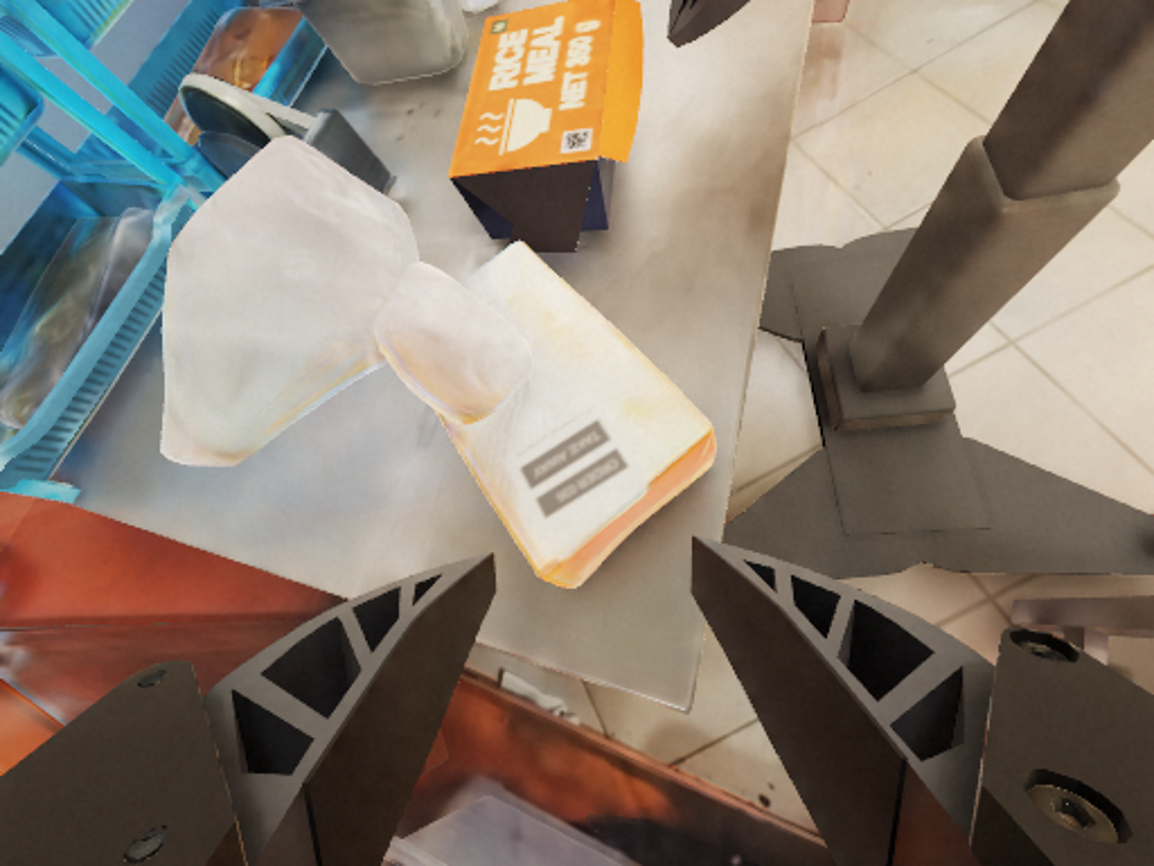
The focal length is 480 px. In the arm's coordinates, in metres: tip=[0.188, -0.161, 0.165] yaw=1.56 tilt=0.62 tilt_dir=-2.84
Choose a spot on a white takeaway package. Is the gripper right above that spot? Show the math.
White takeaway package: pixel (560, 454)
Where the gripper would land: (650, 591)
Error right in the image: about -0.037 m
Error up in the image: about 0.068 m
Image right, in the arm's axes = (cos(yaw), sin(yaw)) = (cos(1.56), sin(1.56)) = (0.011, 1.000)
Image up, in the arm's axes = (-sin(yaw), cos(yaw)) = (-1.000, 0.011)
Move = error right * image right + error up * image up = -0.037 * (0.011, 1.000) + 0.068 * (-1.000, 0.011) = (-0.068, -0.036) m
Target = tip + move = (0.188, -0.161) + (-0.068, -0.036) = (0.120, -0.197) m
Length of the move = sqrt((-0.068)^2 + (-0.036)^2) = 0.077 m
Lined up (within 0.02 m)? 0.077 >= 0.02, so no
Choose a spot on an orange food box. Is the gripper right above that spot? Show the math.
Orange food box: pixel (560, 154)
Where the gripper would land: (650, 591)
Error right in the image: about -0.030 m
Error up in the image: about 0.277 m
Image right, in the arm's axes = (cos(yaw), sin(yaw)) = (cos(1.56), sin(1.56)) = (0.011, 1.000)
Image up, in the arm's axes = (-sin(yaw), cos(yaw)) = (-1.000, 0.011)
Move = error right * image right + error up * image up = -0.030 * (0.011, 1.000) + 0.277 * (-1.000, 0.011) = (-0.277, -0.027) m
Target = tip + move = (0.188, -0.161) + (-0.277, -0.027) = (-0.089, -0.188) m
Length of the move = sqrt((-0.277)^2 + (-0.027)^2) = 0.278 m
Lined up (within 0.02 m)? 0.278 >= 0.02, so no
